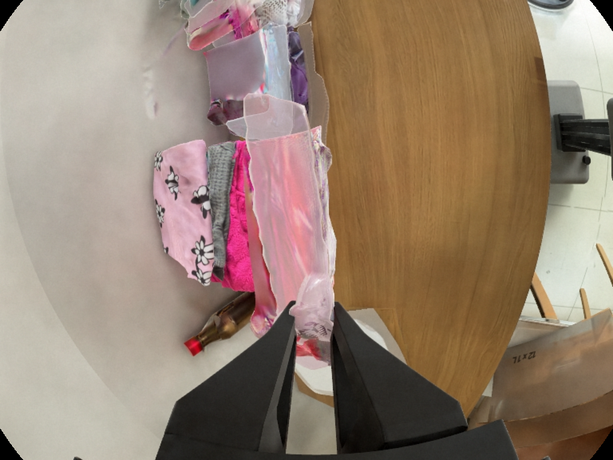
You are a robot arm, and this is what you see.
How far do you reckon the spot at (256,410) is from the spot at (184,186) (centimetres)? Just the number.
Answer: 29.7
Work out which of the folded grey garment at (224,166) and the bagged pink garment at (300,223) is closer to the camera.
Answer: bagged pink garment
Distance between the bagged pink garment at (300,223) and the folded grey garment at (224,166) please
Answer in centimetres. Just the number.
Answer: 20.3
Need the closer of the spot at (256,410) and the brown bottle at (223,320) to the camera.
Answer: spot at (256,410)
I'd like to know the distance between the spot at (279,2) and the brown bottle at (223,320). Answer in centimetres. Just the number.
Answer: 53.6
Need depth of the spot at (543,305) from the camera. Answer in centimetres. Just the number.
Answer: 53.0
